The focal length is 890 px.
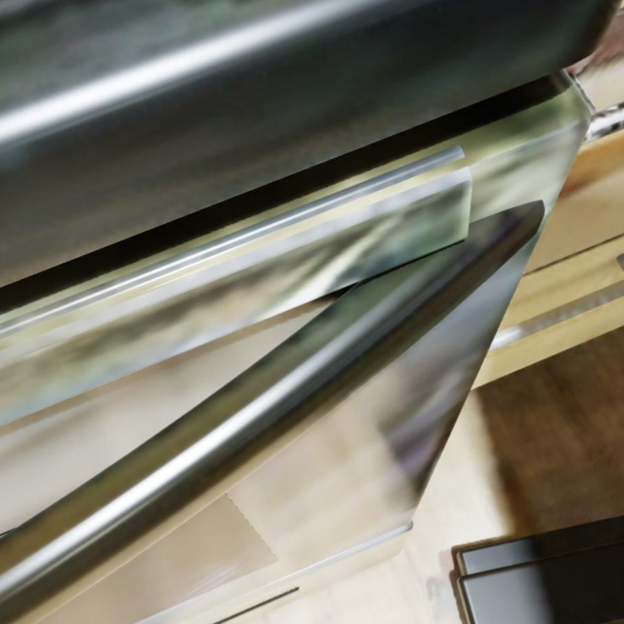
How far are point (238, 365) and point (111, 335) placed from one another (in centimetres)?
5.5

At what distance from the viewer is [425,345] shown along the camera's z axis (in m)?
0.278

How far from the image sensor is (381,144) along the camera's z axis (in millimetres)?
180

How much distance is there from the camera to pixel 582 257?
0.669m

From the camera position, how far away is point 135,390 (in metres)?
0.212

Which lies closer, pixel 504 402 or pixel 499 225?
pixel 499 225

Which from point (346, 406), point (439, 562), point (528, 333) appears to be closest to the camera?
point (346, 406)

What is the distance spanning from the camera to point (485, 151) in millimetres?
179

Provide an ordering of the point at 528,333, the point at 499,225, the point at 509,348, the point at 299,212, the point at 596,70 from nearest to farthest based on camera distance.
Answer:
the point at 299,212, the point at 499,225, the point at 596,70, the point at 528,333, the point at 509,348

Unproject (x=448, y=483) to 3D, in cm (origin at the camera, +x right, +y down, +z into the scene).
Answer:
(15.6, 19.6, 102.0)

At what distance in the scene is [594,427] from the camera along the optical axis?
1035mm

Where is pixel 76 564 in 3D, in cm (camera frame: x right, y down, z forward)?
(-4.8, 5.2, 18.1)

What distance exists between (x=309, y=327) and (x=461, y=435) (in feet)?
2.859

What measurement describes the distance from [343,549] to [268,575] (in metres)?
0.077

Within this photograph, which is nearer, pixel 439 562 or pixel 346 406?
pixel 346 406

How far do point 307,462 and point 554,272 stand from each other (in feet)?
1.221

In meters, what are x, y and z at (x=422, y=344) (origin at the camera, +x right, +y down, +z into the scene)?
(0.034, 0.010, 0.276)

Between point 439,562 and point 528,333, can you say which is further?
point 439,562

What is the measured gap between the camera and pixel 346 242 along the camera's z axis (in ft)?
0.591

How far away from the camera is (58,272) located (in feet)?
0.567

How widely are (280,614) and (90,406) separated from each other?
32.55 inches

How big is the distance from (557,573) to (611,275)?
322mm

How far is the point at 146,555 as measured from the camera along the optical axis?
1.321 feet
